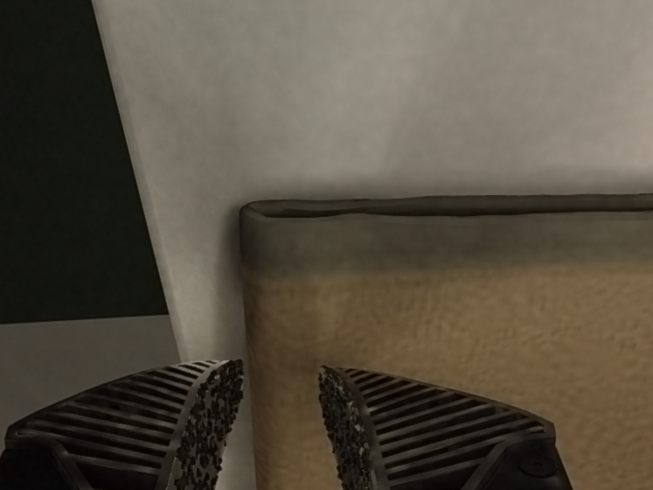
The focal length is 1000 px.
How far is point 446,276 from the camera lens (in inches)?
7.01

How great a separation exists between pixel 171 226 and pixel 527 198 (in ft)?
0.21

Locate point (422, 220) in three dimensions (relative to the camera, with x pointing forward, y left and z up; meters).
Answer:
(0.172, -0.016, 0.004)

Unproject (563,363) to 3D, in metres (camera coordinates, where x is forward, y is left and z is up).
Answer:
(0.196, -0.046, -0.023)

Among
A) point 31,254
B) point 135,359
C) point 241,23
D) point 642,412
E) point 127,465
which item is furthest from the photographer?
point 135,359

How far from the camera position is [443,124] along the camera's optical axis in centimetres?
16.7

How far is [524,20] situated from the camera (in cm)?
15.4

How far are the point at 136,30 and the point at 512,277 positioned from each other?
0.08m

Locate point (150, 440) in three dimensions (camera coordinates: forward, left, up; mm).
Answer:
(139, 24, -27)

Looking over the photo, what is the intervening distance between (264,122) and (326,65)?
0.01 m

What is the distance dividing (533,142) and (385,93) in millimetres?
27

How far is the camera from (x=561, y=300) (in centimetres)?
18.4

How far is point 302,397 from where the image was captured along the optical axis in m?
0.19

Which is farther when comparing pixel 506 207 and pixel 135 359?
pixel 135 359

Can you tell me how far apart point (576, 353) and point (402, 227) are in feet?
0.16

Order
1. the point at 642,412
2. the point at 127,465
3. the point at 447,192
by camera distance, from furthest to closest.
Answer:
1. the point at 642,412
2. the point at 447,192
3. the point at 127,465

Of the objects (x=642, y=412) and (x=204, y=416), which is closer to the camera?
(x=204, y=416)

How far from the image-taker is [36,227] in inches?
30.46

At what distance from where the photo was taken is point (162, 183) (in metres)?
0.17

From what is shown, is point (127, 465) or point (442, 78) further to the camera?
point (442, 78)

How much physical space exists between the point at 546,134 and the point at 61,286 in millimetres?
697

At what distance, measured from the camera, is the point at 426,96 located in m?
0.16

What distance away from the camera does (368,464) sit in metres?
0.13
